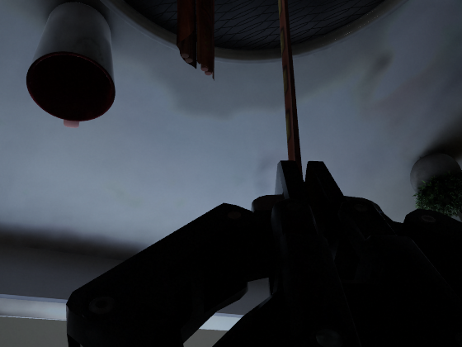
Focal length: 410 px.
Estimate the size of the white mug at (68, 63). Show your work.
True size ≈ 13.6 cm
Endpoints: (64, 3), (74, 128)
Apparent size = √((74 - 64)² + (128 - 3)²) = 125 px
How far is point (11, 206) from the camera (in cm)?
73.6
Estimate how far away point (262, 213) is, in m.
0.133
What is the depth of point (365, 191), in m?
0.854
